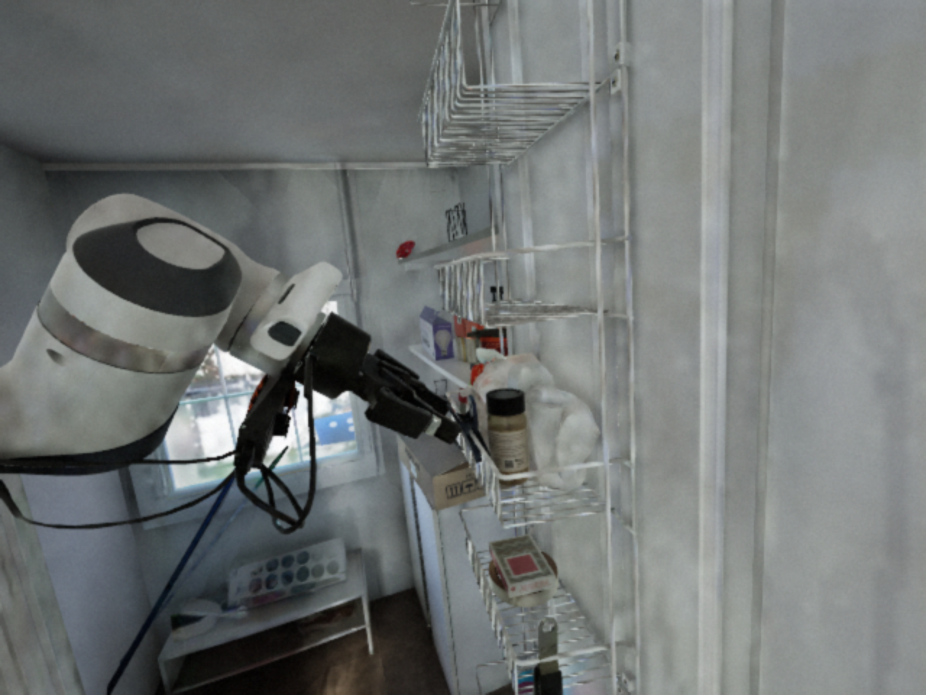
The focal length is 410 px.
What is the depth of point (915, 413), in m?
0.17
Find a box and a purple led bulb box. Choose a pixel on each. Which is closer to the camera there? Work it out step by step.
Box: pixel (512, 559), depth ≈ 57.4 cm
Purple led bulb box: pixel (439, 342), depth ≈ 147.4 cm
Comparison: 57.4 < 147.4
Closer: box
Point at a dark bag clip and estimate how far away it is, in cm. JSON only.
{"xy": [468, 422], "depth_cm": 47.3}
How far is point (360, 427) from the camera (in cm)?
182.3
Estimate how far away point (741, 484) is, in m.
0.27
